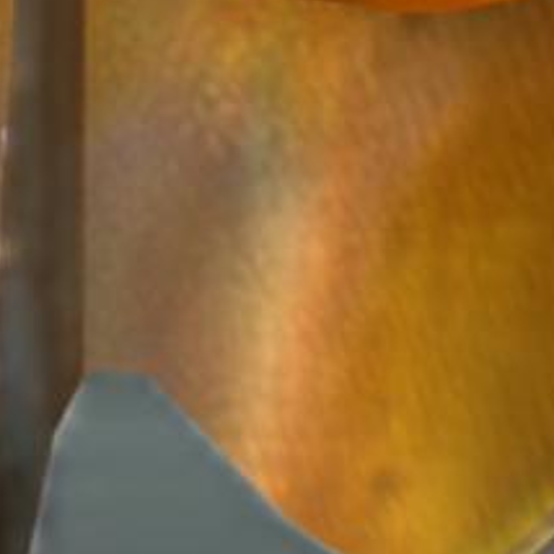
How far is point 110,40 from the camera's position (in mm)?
189

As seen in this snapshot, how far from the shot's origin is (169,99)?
0.614 ft

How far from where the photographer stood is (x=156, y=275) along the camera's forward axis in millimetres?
188

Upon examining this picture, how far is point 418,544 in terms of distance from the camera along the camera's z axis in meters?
0.165

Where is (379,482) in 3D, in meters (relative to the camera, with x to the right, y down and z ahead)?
(0.011, 0.022, 0.170)

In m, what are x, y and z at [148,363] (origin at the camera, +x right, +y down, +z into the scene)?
(-0.015, 0.010, 0.189)

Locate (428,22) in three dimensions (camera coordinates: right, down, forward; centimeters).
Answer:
(1.6, -2.7, 17.1)

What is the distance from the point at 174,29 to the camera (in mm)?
187

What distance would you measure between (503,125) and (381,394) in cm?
3.2

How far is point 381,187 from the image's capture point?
6.83 inches

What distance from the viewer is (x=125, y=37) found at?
188 millimetres

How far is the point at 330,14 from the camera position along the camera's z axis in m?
0.179

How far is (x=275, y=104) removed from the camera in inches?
7.18
